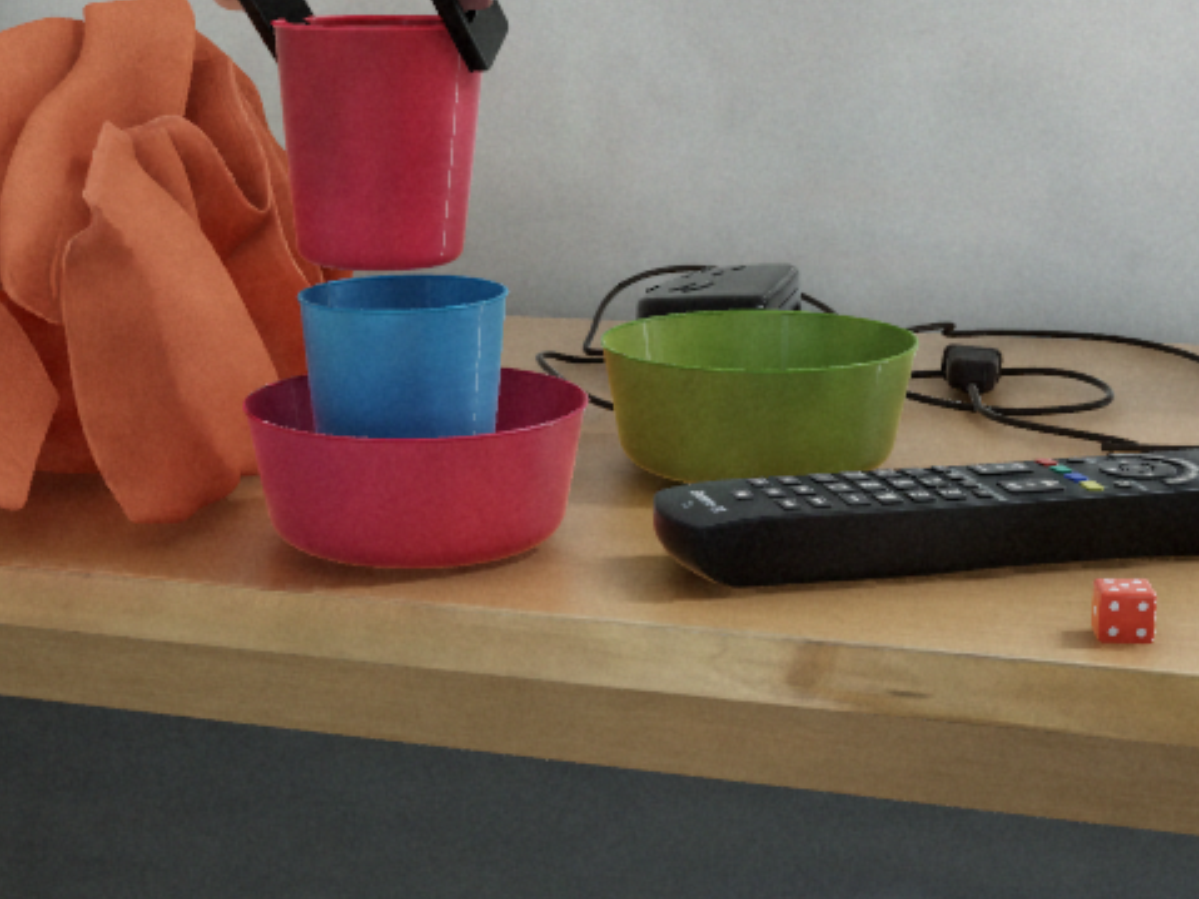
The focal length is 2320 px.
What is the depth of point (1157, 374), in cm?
101.6
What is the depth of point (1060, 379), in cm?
101.3
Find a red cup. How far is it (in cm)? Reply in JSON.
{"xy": [381, 181], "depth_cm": 75.7}
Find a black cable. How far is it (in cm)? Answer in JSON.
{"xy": [959, 359], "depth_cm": 98.6}
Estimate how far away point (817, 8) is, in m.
1.16
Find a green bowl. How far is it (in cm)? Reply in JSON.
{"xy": [724, 421], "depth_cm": 83.2}
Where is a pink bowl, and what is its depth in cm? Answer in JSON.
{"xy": [406, 512], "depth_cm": 75.0}
